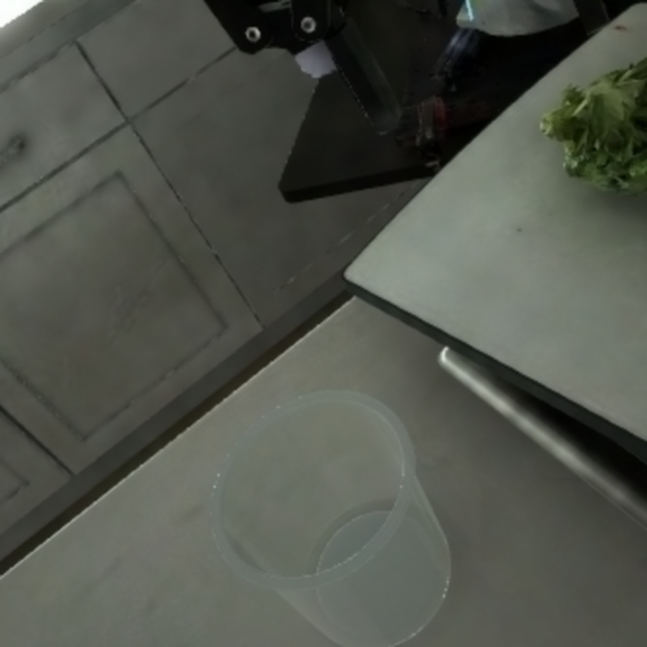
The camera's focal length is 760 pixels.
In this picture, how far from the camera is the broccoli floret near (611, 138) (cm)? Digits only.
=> 28.6
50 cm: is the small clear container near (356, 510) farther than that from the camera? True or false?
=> False
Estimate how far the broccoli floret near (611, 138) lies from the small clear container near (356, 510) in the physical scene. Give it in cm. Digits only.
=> 17.5
